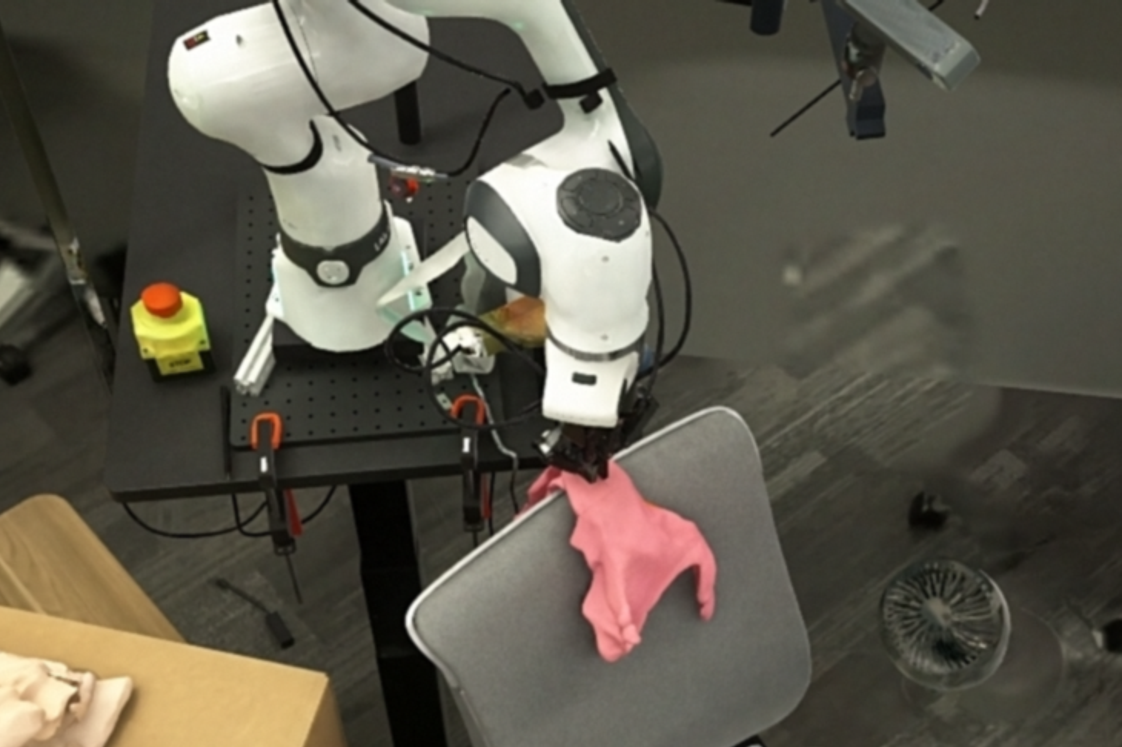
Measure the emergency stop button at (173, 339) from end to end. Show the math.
Actual size: about 11.2 cm
Endpoints: (160, 282), (182, 379)
Size in pixels = sqrt((182 - 160)^2 + (379 - 282)^2) = 99 px
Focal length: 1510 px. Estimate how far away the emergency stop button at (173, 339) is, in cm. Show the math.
Distance from the camera = focal length * actual size / size in pixels = 1510 * 11.2 / 99 = 170.8 cm
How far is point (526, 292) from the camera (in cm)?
125.3
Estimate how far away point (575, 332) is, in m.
1.250
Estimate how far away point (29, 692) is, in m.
1.363
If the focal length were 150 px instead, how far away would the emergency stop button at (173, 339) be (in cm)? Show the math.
Distance from the camera = focal length * actual size / size in pixels = 150 * 11.2 / 99 = 17.0 cm
